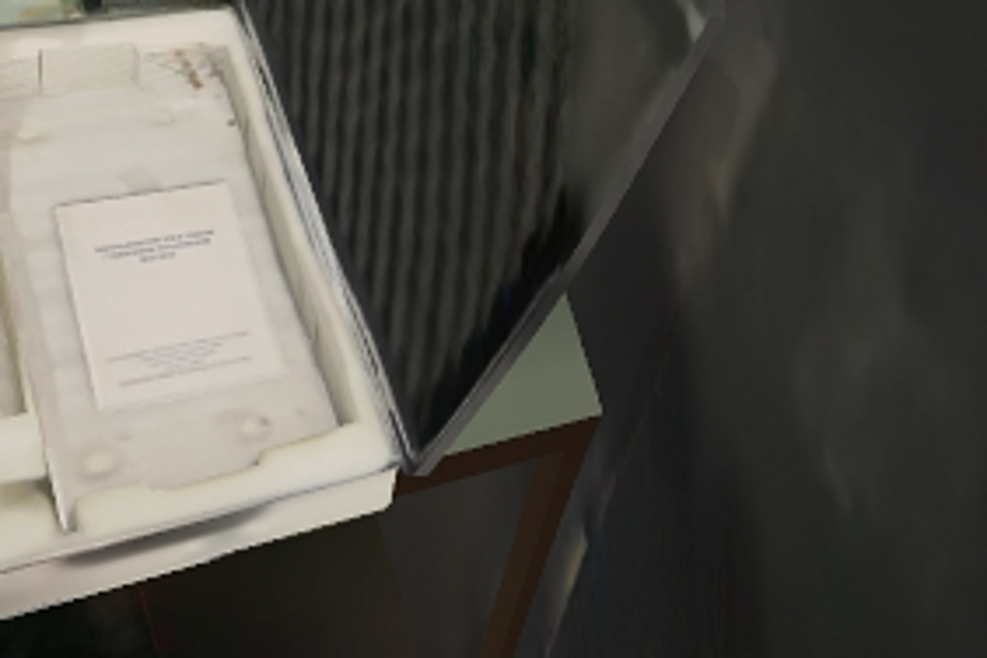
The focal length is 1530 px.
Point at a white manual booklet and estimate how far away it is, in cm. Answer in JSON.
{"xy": [169, 288], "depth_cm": 138.5}
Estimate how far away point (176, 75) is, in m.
1.56
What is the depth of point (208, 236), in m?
1.44
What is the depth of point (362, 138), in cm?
138.7
